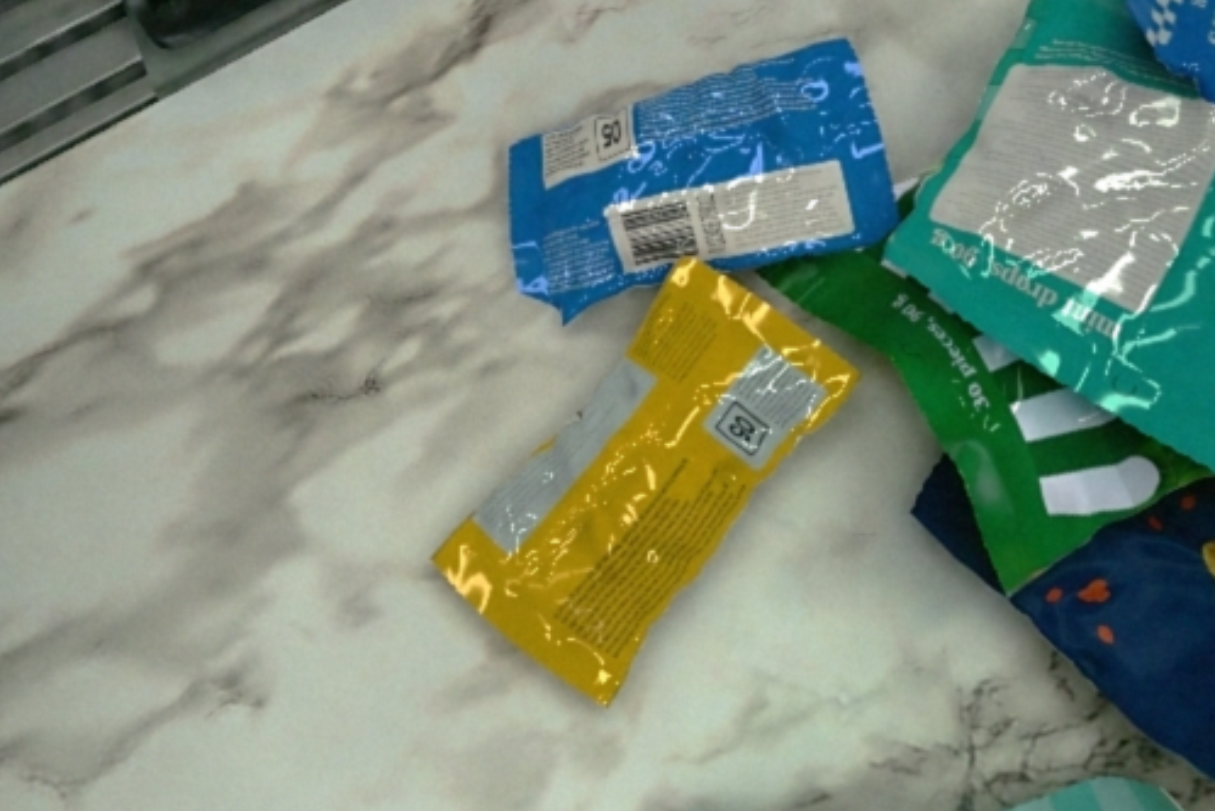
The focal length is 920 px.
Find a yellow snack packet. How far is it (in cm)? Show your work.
Position in the image: (580, 495)
Endpoints: (513, 640), (771, 307)
Size in pixels = √((771 - 513)² + (640 - 307)²) = 421 px
Physical size ≈ 11.6 cm
Depth = focal length × physical size / size in pixels = 920 × 11.6 / 421 = 25.3 cm
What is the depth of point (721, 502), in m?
0.252
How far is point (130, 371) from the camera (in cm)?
28.9
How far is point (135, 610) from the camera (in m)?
0.261
